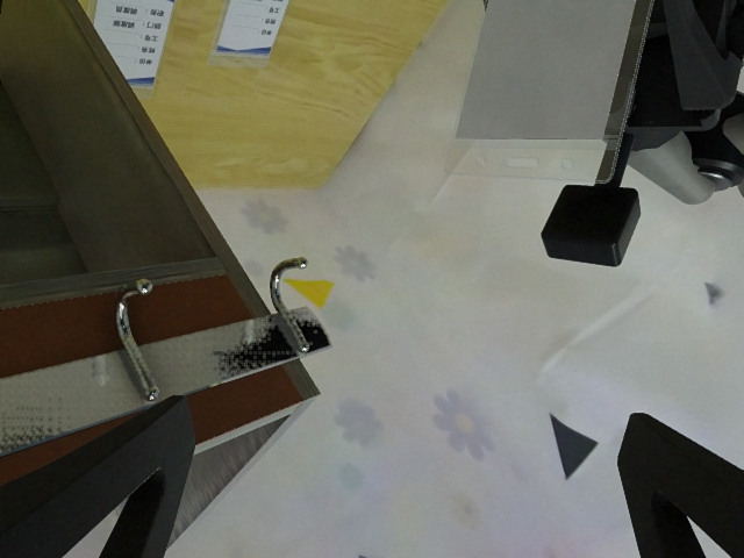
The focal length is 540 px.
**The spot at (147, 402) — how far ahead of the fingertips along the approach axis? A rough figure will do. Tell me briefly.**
Around 7 centimetres to go.

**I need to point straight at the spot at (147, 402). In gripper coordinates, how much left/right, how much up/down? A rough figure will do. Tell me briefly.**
Shift 10 centimetres to the left and 6 centimetres down.

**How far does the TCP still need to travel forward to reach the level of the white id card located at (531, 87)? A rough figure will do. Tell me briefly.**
About 16 centimetres.

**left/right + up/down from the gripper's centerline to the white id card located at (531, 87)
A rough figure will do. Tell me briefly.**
I'd say 5 centimetres to the right and 4 centimetres up.

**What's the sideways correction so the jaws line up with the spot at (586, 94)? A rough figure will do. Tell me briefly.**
It's 7 centimetres to the right.

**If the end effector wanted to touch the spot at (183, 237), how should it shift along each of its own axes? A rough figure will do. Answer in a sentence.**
The gripper should go 12 centimetres to the left, 4 centimetres down and 19 centimetres forward.

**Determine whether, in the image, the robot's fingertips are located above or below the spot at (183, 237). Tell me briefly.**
In the image, the robot's fingertips are below the spot at (183, 237).

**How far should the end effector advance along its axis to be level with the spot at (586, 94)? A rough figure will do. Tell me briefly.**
14 centimetres ahead.

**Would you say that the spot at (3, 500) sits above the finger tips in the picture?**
No.

